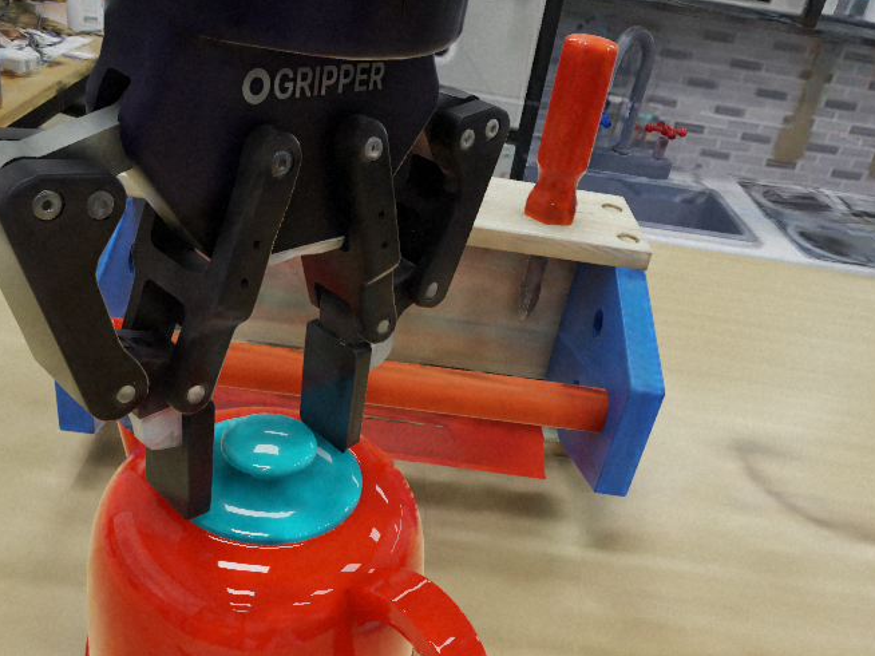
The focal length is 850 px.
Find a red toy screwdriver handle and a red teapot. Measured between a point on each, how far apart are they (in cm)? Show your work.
Red toy screwdriver handle: pixel (575, 74), depth ≈ 35.4 cm
Red teapot: pixel (281, 624), depth ≈ 21.9 cm
Gap across the image ≈ 22.0 cm
Depth gap = 35.4 − 21.9 = 13.5 cm
Total distance = √(gap across the image² + depth gap²) = √(22.0² + 13.5²) = 25.8 cm
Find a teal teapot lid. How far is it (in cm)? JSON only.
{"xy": [284, 481], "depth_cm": 24.3}
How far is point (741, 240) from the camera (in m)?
0.922
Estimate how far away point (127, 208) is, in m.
0.365
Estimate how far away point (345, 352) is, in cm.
24.1
